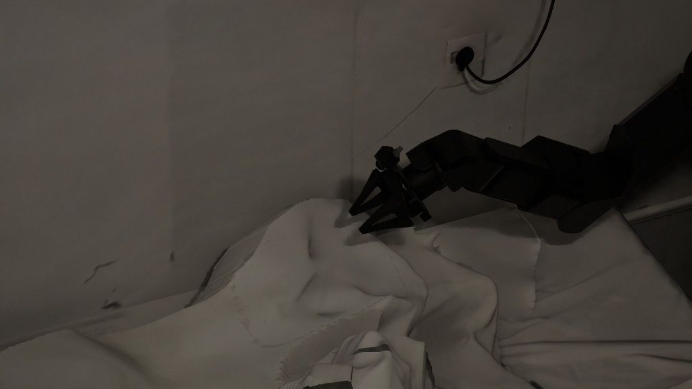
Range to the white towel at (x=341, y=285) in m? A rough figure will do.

Roughly 3.9 m from the viewpoint.

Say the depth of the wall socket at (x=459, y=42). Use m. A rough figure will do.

About 4.1 m from the camera.

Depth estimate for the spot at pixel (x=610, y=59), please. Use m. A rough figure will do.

Somewhere near 4.2 m.

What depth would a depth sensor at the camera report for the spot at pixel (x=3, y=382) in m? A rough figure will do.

Around 3.9 m.

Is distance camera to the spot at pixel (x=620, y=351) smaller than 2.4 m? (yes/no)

no

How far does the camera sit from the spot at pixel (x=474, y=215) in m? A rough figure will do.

It's 4.3 m away.

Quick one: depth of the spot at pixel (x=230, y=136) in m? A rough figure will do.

I'd say 4.0 m.

